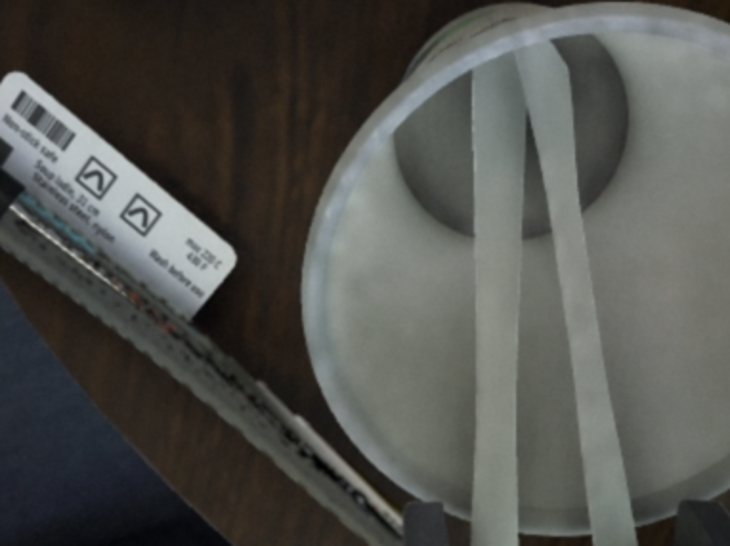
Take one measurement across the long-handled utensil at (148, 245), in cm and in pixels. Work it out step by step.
Real size ≈ 3.5 cm
Endpoints: (95, 314), (181, 205)
Apparent size = √((181 - 95)² + (314 - 205)²) = 139 px
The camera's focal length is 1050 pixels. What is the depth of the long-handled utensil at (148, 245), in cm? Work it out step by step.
Depth = focal length × real size / apparent size = 1050 × 3.5 / 139 = 26.4 cm
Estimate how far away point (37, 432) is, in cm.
104.2
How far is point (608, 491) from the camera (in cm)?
17.6
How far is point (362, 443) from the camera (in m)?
0.17
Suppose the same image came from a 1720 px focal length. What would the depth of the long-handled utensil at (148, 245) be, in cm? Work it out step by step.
Depth = focal length × real size / apparent size = 1720 × 3.5 / 139 = 43.3 cm
